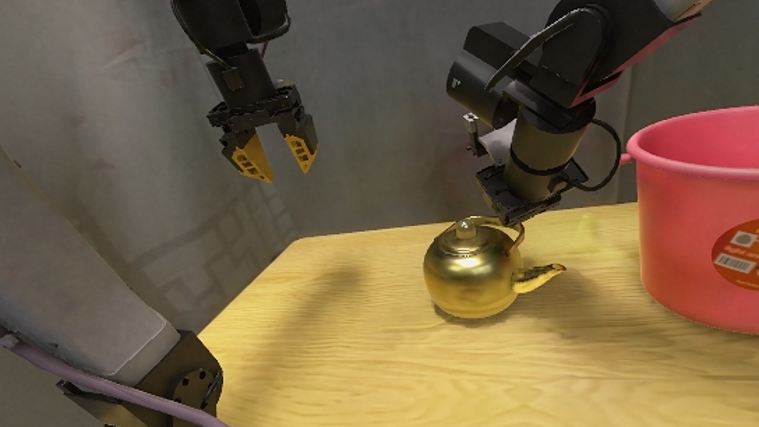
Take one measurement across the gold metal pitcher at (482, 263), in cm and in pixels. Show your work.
Real size ≈ 14.1 cm
Endpoints: (431, 296), (524, 237)
Apparent size = √((524 - 431)² + (296 - 237)²) = 110 px
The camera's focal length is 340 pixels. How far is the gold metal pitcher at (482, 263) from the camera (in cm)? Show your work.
Distance = focal length · real size / apparent size = 340 · 14.1 / 110 = 43.6 cm
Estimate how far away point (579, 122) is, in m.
0.26
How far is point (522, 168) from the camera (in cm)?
31.7
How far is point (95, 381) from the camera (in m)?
0.21
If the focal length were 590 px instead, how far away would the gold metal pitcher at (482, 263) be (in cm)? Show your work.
Distance = focal length · real size / apparent size = 590 · 14.1 / 110 = 75.6 cm
